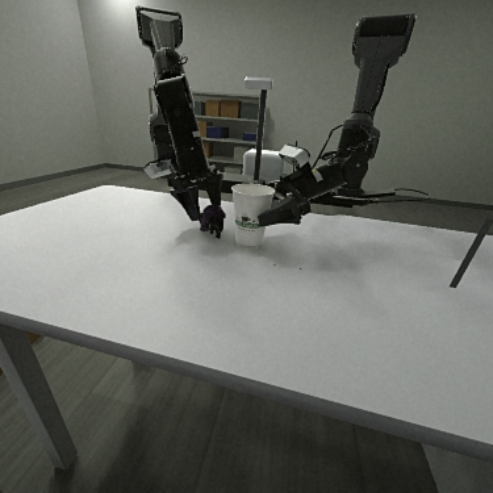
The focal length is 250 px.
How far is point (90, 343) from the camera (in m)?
0.295
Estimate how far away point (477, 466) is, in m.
0.637
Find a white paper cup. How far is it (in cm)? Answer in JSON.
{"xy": [247, 196], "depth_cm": 44.8}
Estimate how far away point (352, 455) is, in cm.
82.3
